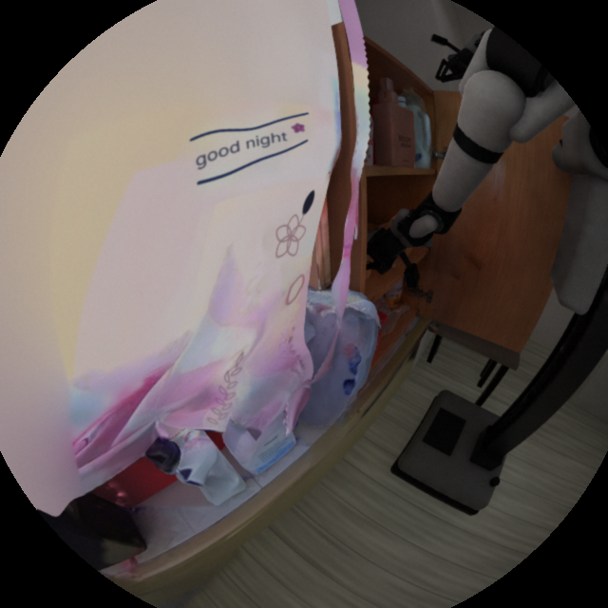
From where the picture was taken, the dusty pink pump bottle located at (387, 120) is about 14.2 inches away.
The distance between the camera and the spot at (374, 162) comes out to 21.5 inches.
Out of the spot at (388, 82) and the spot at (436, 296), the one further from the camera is the spot at (436, 296).
